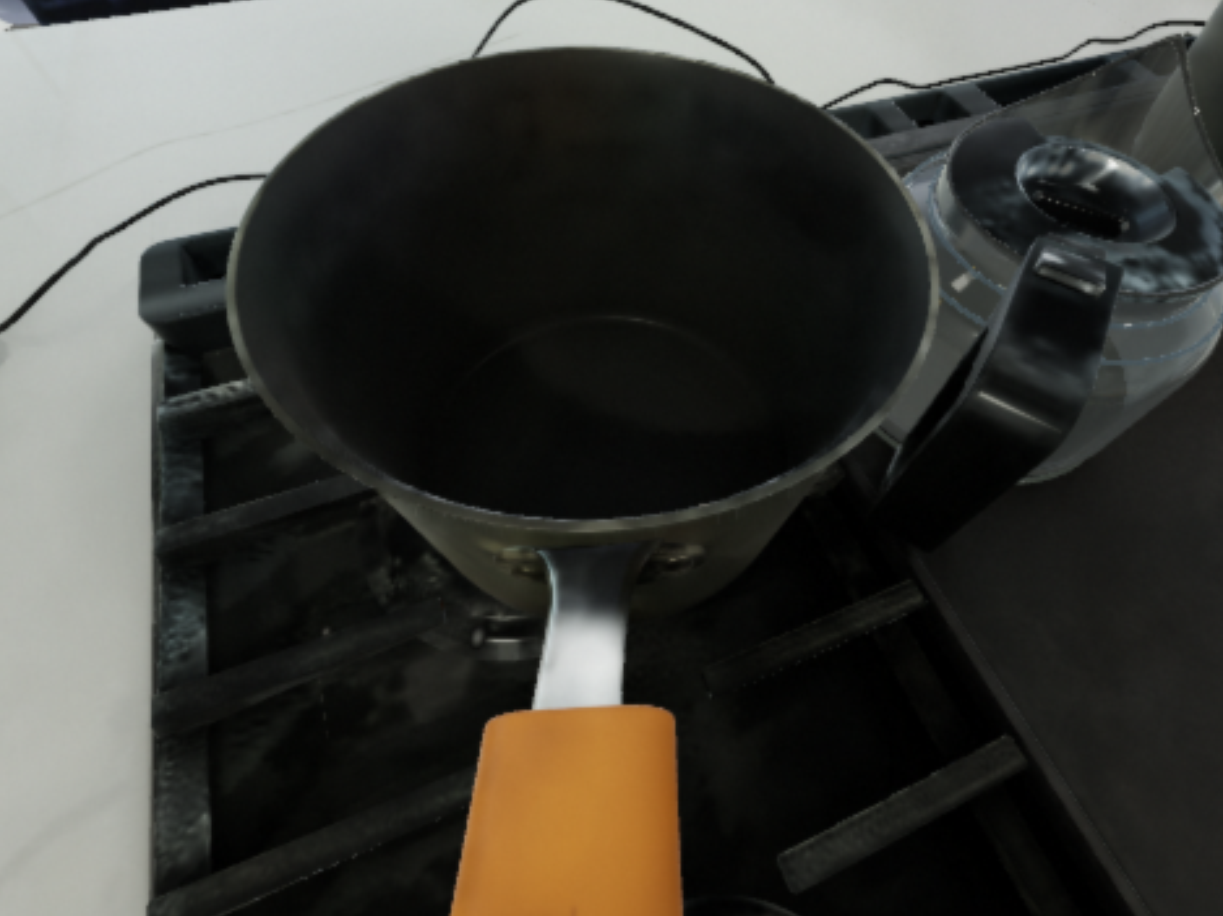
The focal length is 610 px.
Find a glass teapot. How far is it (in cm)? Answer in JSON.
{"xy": [1109, 251], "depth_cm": 18.6}
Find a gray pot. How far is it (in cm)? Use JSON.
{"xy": [705, 319], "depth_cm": 26.8}
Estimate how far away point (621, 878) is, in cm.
6.7
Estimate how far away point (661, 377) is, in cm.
26.6
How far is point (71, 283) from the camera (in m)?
0.33
